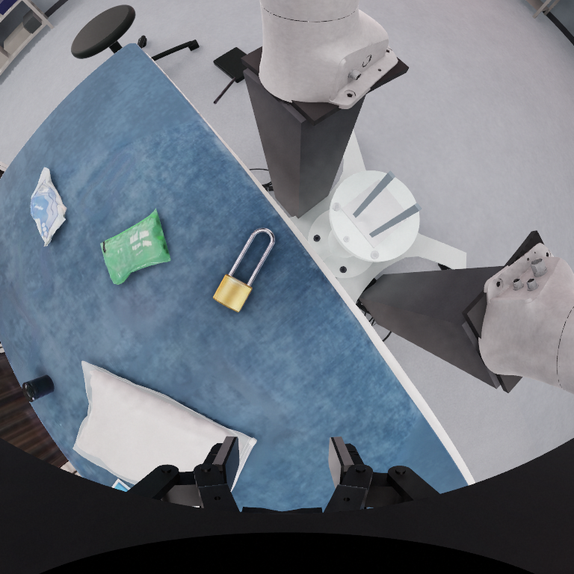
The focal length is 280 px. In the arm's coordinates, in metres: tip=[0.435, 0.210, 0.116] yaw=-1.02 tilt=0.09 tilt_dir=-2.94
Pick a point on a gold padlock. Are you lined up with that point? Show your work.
Gold padlock: at (226, 293)
Where the gripper would land: (290, 363)
Error right in the picture ≈ -0.077 m
Error up in the picture ≈ 0.089 m
Picture right, in the arm's axes = (cos(yaw), sin(yaw)) = (cos(-1.02), sin(-1.02)) = (0.523, -0.852)
Picture up, in the arm's axes = (-sin(yaw), cos(yaw)) = (0.852, 0.523)
Move = error right × picture right + error up × picture up = -0.077 × (0.523, -0.852) + 0.089 × (0.852, 0.523) = (0.036, 0.112) m
Goal = tip + move = (0.435, 0.210) + (0.036, 0.112) = (0.471, 0.322) m
Distance to move = √(0.036² + 0.112²) = 0.118 m
Lined up (within 0.02 m)? 0.118 ≥ 0.02, so no
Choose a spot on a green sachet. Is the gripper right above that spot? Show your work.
Green sachet: at (132, 251)
Where the gripper would land: (290, 363)
Error right in the picture ≈ -0.208 m
Error up in the picture ≈ 0.144 m
Picture right, in the arm's axes = (cos(yaw), sin(yaw)) = (cos(-1.02), sin(-1.02)) = (0.523, -0.852)
Picture up, in the arm's axes = (-sin(yaw), cos(yaw)) = (0.852, 0.523)
Move = error right × picture right + error up × picture up = -0.208 × (0.523, -0.852) + 0.144 × (0.852, 0.523) = (0.014, 0.253) m
Goal = tip + move = (0.435, 0.210) + (0.014, 0.253) = (0.449, 0.463) m
Distance to move = √(0.014² + 0.253²) = 0.253 m
Lined up (within 0.02 m)? 0.253 ≥ 0.02, so no
